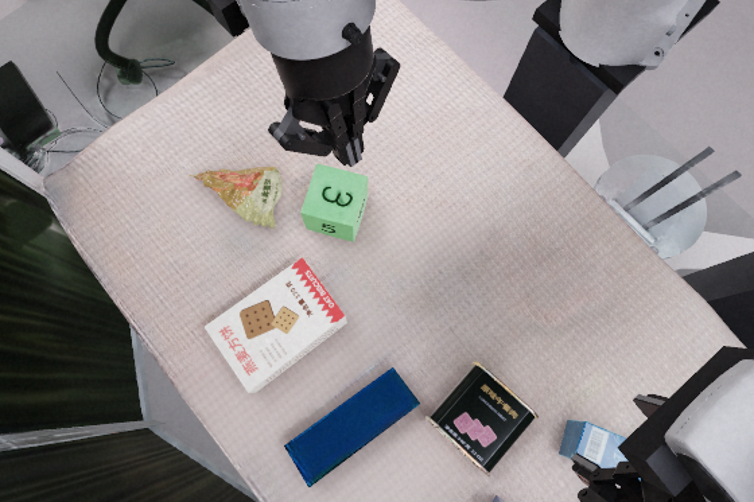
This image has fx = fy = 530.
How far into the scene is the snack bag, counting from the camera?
699 mm.
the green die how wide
75 mm.
